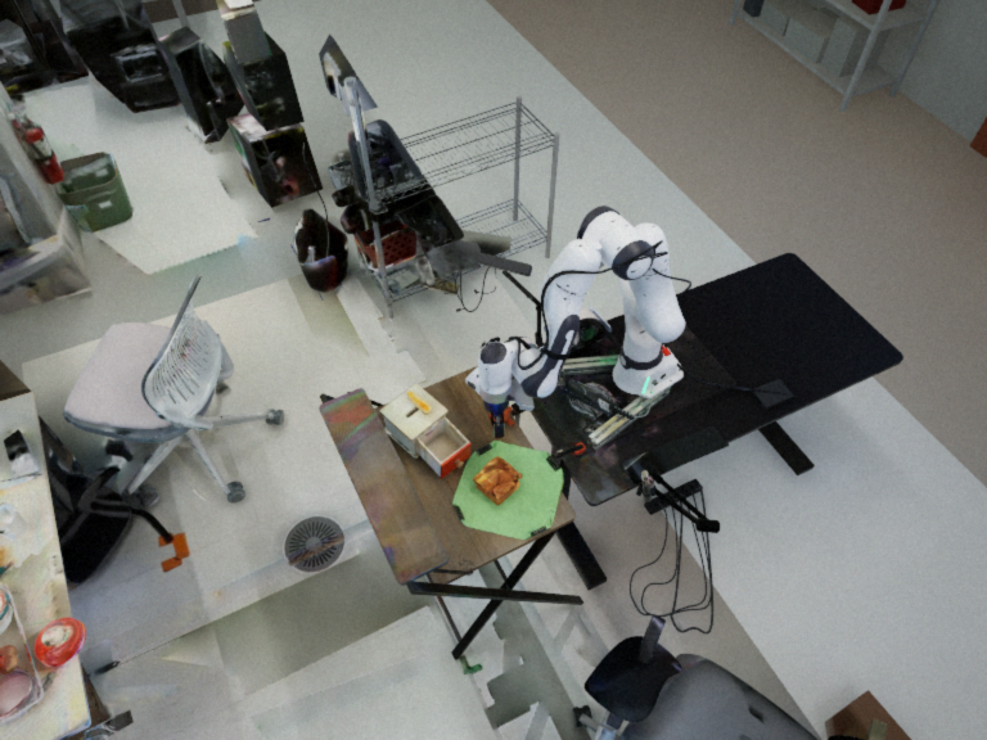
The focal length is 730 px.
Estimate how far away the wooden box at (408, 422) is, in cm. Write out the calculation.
Physical size ~ 18.1 cm
Edge pixels: (394, 439), (431, 397)
Apparent size = sqrt((431 - 394)**2 + (439 - 397)**2) = 56 px
Distance from the camera = focal length * physical size / apparent size = 730 * 18.1 / 56 = 235.9 cm
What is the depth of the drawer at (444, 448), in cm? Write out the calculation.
Physical size ~ 15.1 cm
Edge pixels: (426, 429), (461, 466)
Apparent size = sqrt((461 - 426)**2 + (466 - 429)**2) = 51 px
Distance from the camera = focal length * physical size / apparent size = 730 * 15.1 / 51 = 216.1 cm
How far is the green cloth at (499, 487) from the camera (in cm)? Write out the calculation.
Physical size ~ 29.5 cm
Edge pixels: (461, 478), (558, 501)
Apparent size = sqrt((558 - 461)**2 + (501 - 478)**2) = 100 px
Distance from the camera = focal length * physical size / apparent size = 730 * 29.5 / 100 = 215.3 cm
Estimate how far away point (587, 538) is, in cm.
283.3
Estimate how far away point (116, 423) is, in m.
2.575
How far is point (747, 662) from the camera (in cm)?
255.1
